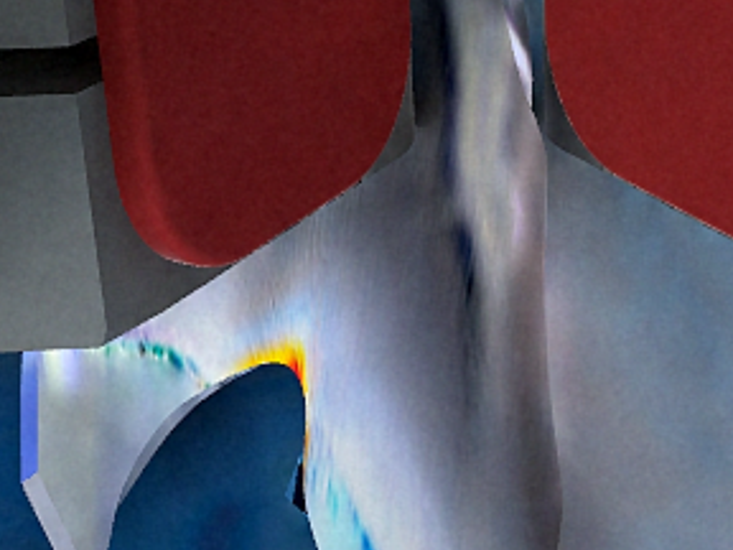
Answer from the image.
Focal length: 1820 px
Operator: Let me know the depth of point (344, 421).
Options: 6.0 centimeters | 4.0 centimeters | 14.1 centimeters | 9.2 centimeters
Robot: 14.1 centimeters
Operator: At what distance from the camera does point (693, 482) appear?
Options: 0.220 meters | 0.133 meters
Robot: 0.133 meters
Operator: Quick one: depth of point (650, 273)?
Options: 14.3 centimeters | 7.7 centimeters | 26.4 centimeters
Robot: 14.3 centimeters
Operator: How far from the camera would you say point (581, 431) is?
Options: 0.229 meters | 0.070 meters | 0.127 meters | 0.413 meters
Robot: 0.127 meters
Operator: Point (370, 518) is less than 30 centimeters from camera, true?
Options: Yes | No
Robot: Yes
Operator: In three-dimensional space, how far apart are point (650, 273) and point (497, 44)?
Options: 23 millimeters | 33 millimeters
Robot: 23 millimeters
